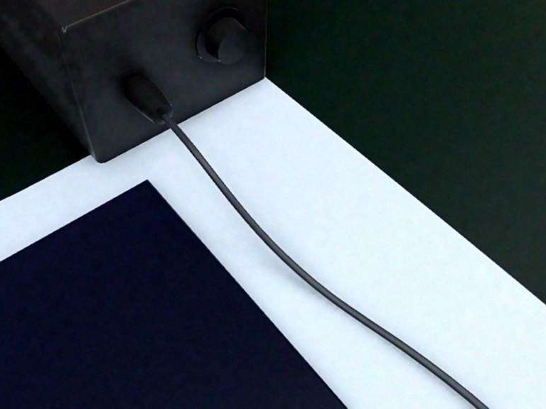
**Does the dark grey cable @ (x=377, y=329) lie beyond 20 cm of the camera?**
Yes.

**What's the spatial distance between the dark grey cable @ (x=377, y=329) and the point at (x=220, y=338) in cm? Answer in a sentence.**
The distance is about 7.9 cm.

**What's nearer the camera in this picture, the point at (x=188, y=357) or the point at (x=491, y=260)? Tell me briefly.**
Looks like the point at (x=188, y=357).

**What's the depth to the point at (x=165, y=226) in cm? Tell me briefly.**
33.8 cm, roughly.

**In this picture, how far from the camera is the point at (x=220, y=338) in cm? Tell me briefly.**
Roughly 29.8 cm from the viewpoint.

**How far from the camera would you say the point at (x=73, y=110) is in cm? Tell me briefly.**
Maybe 35.2 cm.

